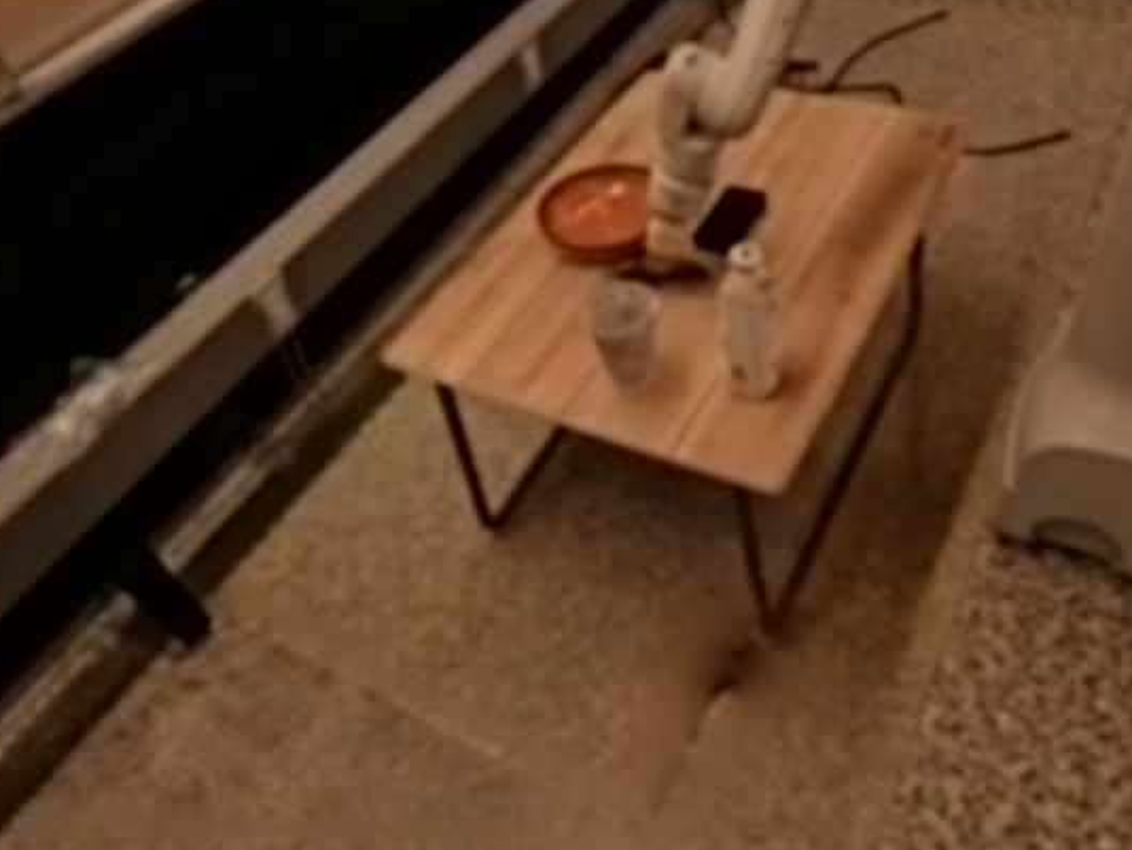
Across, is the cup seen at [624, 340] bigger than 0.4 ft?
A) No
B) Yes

A

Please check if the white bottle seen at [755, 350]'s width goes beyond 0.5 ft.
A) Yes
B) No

B

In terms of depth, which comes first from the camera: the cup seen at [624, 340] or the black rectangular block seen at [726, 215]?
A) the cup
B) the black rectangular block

A

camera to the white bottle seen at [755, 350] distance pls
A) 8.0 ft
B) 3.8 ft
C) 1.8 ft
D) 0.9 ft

B

